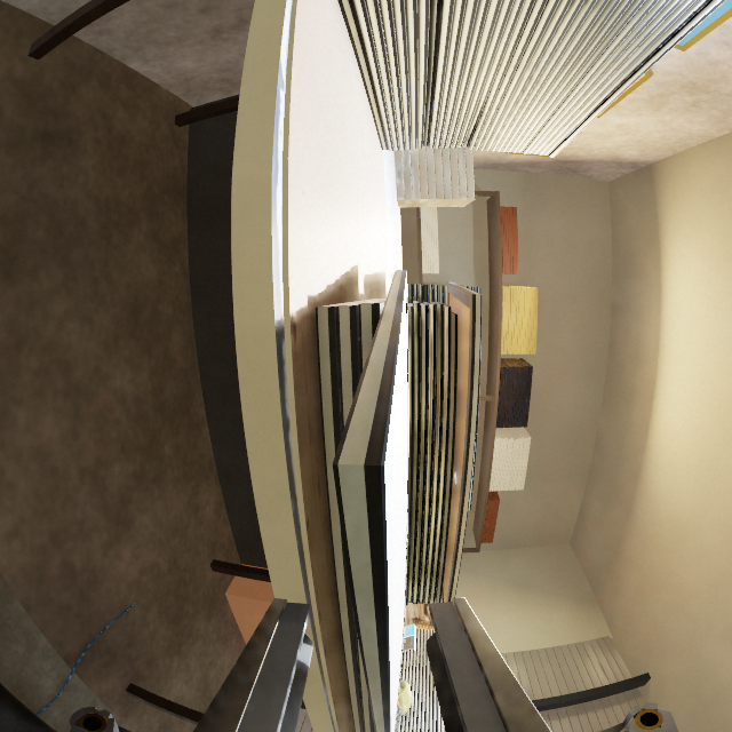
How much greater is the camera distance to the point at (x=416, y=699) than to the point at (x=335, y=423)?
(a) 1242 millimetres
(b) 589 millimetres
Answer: b
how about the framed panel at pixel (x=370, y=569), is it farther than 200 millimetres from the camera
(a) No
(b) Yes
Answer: a
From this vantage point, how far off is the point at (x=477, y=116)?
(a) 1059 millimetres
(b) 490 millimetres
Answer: b
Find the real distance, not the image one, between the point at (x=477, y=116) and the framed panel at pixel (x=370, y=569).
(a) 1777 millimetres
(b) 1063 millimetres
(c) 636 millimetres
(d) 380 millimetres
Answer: c
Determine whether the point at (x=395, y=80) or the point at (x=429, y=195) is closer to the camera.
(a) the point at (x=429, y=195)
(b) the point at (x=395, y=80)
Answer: b
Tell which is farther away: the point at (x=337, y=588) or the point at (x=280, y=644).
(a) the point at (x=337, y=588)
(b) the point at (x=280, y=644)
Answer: a
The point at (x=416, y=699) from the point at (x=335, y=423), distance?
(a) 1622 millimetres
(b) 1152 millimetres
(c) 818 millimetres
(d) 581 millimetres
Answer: b
